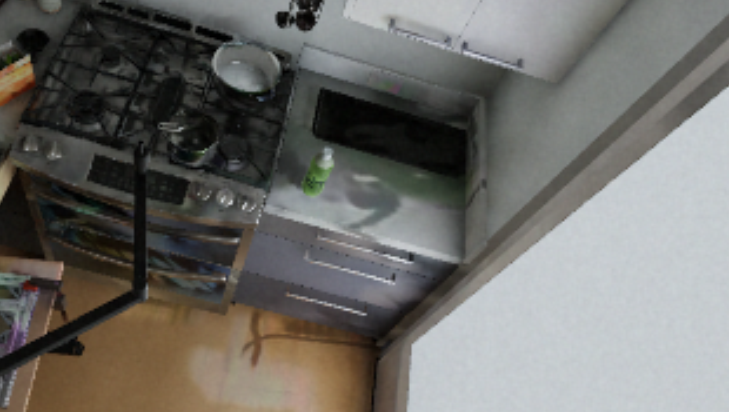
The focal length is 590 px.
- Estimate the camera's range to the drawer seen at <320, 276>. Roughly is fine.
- 219 centimetres
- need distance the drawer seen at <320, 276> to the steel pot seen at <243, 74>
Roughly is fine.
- 78 centimetres
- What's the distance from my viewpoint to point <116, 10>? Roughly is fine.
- 195 centimetres
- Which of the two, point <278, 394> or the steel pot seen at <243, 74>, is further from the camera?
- Point <278, 394>
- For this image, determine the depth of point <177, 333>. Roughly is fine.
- 239 centimetres
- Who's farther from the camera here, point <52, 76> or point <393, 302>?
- Point <393, 302>
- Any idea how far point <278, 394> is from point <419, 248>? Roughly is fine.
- 97 centimetres
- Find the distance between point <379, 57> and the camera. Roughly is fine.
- 212 centimetres
